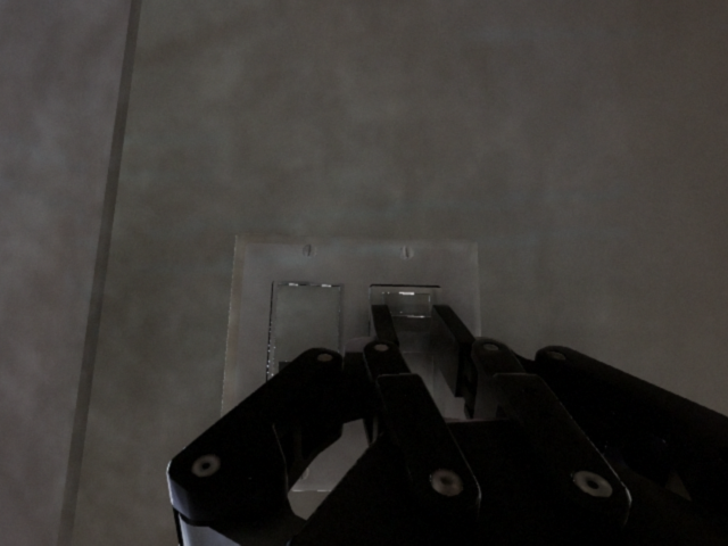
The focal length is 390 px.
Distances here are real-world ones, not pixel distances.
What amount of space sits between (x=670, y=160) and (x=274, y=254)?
0.210m

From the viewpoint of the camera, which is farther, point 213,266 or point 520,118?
point 520,118

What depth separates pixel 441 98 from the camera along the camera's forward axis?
20.9 cm

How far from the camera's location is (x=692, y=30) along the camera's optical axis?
0.756 feet

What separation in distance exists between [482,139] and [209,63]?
0.150 metres

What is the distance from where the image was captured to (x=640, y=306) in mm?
195

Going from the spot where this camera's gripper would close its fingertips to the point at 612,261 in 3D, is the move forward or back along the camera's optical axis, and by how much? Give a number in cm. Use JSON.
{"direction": "forward", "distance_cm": 2.7}

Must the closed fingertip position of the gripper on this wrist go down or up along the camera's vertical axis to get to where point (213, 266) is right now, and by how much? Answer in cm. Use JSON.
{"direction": "up", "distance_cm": 2.6}

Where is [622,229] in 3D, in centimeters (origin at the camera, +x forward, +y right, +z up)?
(20.3, 12.9, 2.2)

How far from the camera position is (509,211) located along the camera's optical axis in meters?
0.199

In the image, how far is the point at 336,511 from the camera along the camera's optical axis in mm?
70

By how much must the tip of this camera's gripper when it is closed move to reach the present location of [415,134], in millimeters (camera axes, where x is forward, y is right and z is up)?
(31, 7, 95)

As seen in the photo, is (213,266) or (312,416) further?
(213,266)

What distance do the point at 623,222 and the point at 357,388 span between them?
16.9 cm

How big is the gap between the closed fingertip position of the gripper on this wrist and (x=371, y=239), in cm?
4.5

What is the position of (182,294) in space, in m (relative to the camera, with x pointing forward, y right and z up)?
(0.177, -0.086, -0.010)

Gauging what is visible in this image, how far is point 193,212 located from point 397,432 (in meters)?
0.152

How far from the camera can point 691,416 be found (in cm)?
9.6

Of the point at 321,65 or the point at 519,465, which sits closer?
the point at 519,465

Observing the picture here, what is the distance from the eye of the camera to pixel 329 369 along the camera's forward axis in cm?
11.1

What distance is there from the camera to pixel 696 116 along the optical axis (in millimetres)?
219

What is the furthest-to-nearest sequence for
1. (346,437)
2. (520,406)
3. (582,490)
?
1. (346,437)
2. (520,406)
3. (582,490)

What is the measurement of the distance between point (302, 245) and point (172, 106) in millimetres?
103

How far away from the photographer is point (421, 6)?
21.9 centimetres

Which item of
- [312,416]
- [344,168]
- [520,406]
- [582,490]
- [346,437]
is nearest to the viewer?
[582,490]

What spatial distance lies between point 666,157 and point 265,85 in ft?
0.701

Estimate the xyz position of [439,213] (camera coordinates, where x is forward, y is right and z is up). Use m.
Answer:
(0.196, 0.037, 0.030)
